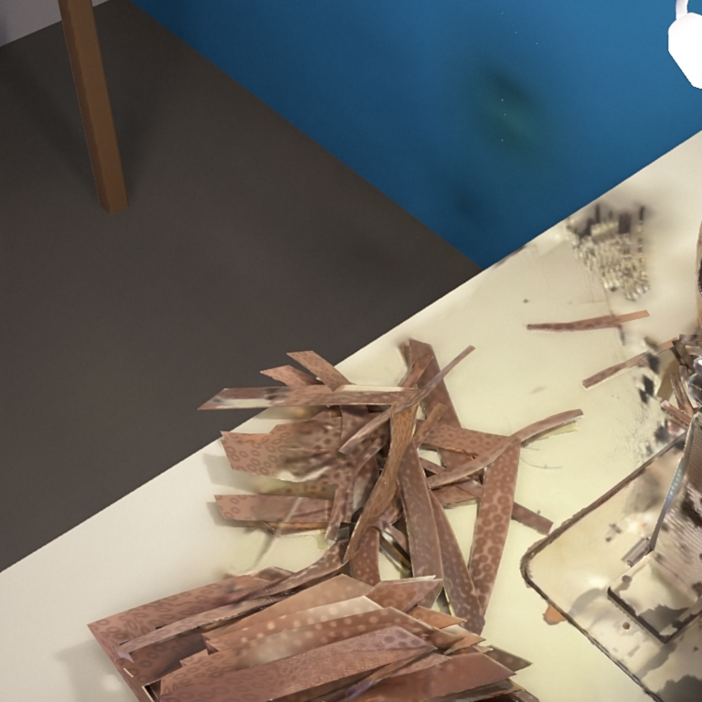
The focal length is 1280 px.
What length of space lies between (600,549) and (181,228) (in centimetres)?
151.0

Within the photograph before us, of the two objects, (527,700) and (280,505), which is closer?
(527,700)

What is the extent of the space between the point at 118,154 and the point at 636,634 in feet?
5.304

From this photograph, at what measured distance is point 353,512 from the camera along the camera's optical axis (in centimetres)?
106.8

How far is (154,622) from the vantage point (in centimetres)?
96.7

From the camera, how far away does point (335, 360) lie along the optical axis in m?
2.184

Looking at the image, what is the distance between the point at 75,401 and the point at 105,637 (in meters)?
1.192

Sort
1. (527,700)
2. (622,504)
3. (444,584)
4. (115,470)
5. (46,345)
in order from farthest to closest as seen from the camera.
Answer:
(46,345) → (115,470) → (622,504) → (444,584) → (527,700)

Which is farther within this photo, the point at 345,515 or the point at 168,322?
the point at 168,322

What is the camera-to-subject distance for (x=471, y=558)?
1042 millimetres

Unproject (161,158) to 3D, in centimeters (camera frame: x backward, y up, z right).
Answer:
(-255.7, 38.4, -37.8)

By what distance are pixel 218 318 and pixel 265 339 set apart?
0.099 meters

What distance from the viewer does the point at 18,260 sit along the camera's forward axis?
7.750 feet

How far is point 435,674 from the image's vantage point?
2.945 feet

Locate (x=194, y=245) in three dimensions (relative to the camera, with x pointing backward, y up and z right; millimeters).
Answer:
(-2383, 196, -292)

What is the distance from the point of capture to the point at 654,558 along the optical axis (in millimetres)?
1031

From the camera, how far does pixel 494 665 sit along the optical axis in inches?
35.89
